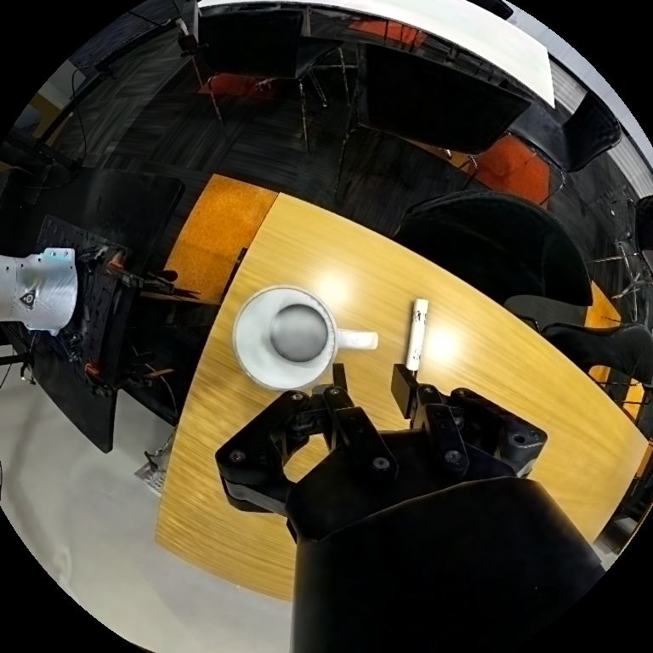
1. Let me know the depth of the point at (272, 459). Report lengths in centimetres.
7.6 cm
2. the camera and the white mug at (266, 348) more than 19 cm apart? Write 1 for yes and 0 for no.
1
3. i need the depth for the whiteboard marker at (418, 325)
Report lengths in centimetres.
31.2 cm
